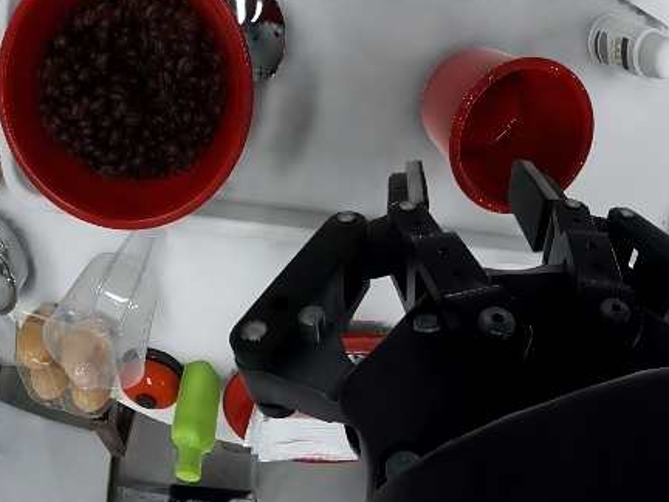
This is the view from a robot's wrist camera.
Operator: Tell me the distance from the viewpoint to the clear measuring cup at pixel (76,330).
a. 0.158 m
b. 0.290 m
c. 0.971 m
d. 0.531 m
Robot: b. 0.290 m
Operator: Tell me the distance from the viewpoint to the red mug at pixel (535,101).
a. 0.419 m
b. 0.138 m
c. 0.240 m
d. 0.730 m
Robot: c. 0.240 m
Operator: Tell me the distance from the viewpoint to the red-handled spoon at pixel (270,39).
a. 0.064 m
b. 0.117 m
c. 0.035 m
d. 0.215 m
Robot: d. 0.215 m
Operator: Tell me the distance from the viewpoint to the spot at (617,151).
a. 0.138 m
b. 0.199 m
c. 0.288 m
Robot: c. 0.288 m
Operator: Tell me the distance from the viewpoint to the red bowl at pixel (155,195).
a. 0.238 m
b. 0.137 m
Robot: a. 0.238 m
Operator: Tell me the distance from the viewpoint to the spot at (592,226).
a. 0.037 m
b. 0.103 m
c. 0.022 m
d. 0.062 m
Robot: b. 0.103 m
